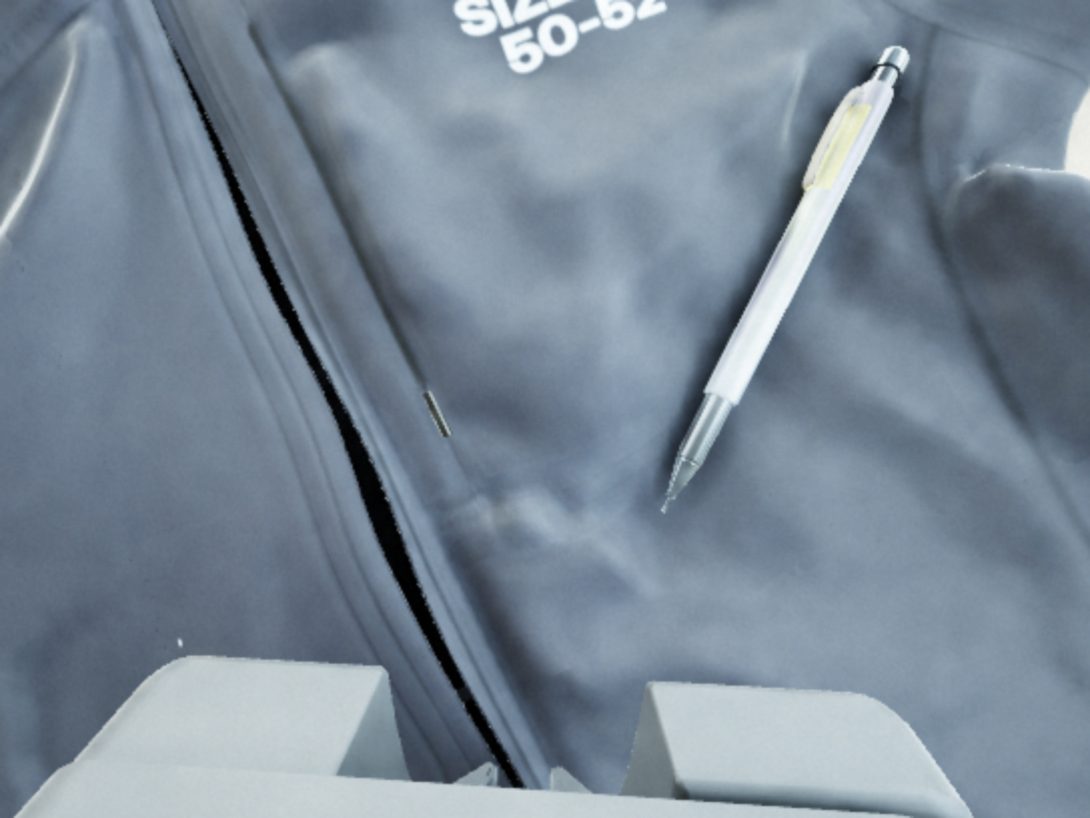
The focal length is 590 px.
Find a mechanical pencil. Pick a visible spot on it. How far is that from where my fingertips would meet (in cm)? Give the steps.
Where the fingertips would meet: pixel (520, 780), depth ≈ 14.5 cm
Mechanical pencil: pixel (746, 345), depth ≈ 16.1 cm
Ahead = object depth − fingertip depth = 16.1 − 14.5 = 1.6 cm
Right of the fingertips ≈ 6.1 cm
Down from the fingertips ≈ -10.9 cm
Distance = √(ahead² + right² + down²) = √(1.6² + 6.1² + (-10.9)²) = 12.6 cm
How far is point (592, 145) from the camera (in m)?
0.16
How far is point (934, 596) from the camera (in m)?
0.16
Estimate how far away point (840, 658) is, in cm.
15.2
